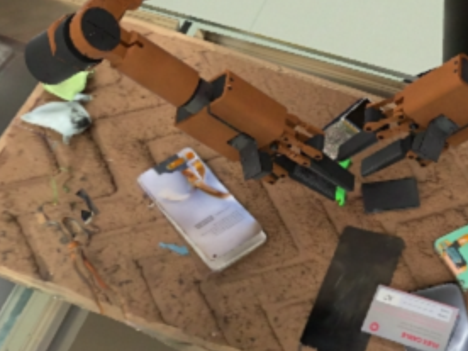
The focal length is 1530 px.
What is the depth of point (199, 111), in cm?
156.2
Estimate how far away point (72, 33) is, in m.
1.488
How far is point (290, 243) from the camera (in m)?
1.774
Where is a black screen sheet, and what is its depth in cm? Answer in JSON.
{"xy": [341, 302], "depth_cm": 172.2}
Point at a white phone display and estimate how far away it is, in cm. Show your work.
Pixel: (209, 234)
Opposite edges: (178, 229), (225, 189)
Apparent size = sqrt((225 - 178)**2 + (229 - 189)**2) = 62 px
True size ~ 7.4 cm
Distance from the camera = focal length * true size / apparent size = 1530 * 7.4 / 62 = 182.6 cm
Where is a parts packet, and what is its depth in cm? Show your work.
Pixel: (419, 333)
Opposite edges: (371, 306), (451, 333)
Apparent size = sqrt((451 - 371)**2 + (333 - 306)**2) = 84 px
True size ~ 9.4 cm
Distance from the camera = focal length * true size / apparent size = 1530 * 9.4 / 84 = 171.2 cm
